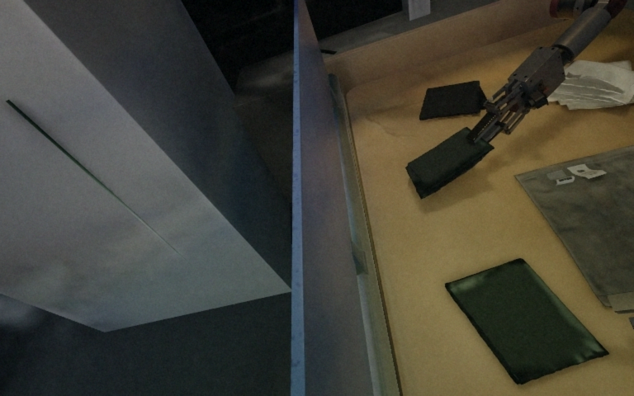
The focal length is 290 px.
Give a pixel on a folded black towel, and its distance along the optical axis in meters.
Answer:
[461, 102], 0.843 meters

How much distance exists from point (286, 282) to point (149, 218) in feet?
2.24

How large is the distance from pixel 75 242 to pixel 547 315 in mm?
1384

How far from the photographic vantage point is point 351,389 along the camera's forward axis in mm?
266

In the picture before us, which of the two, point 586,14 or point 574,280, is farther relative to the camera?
point 586,14

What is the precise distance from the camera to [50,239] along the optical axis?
1.05 m

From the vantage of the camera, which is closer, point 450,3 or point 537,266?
point 537,266

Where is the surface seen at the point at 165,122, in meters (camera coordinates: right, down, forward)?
(-0.436, -0.217, 0.844)

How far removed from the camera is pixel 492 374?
0.45 m

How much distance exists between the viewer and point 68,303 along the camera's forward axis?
139.6 cm

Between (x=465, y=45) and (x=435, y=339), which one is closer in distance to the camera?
(x=435, y=339)

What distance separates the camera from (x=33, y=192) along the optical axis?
0.88m

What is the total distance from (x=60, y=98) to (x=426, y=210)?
88.7 cm

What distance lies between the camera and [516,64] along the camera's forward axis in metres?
0.90

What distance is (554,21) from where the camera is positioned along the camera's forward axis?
1038mm

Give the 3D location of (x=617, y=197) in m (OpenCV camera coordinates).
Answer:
(0.570, -0.001, 0.557)

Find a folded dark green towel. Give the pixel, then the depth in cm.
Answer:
(452,157), 61.8 cm

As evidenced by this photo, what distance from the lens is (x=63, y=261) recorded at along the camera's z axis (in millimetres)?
1152

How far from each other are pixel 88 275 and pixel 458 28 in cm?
174.6
